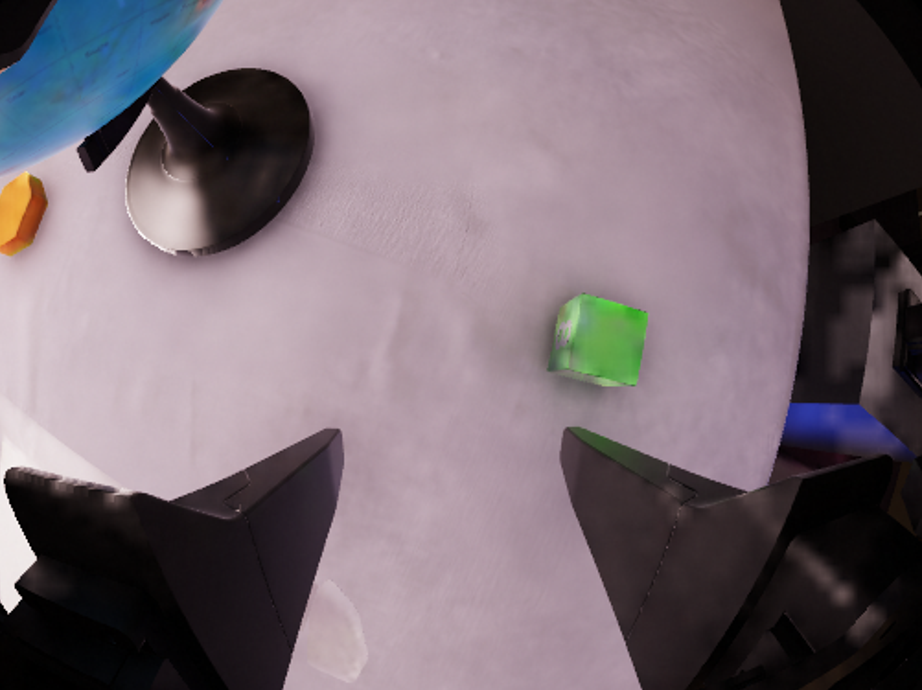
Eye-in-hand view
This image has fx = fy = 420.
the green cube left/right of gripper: Right
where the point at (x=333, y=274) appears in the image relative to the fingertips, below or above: Above
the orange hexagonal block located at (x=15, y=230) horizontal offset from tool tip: 9.7 inches to the left
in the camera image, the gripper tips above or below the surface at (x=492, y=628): Above
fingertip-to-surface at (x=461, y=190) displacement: 0.3 inches to the right, then 2.9 inches up, then 3.3 inches forward
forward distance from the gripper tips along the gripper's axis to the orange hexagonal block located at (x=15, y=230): 2.8 inches
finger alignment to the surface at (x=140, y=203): 5.6 inches to the left, then 3.1 inches up
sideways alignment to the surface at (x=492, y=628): 0.8 inches to the right
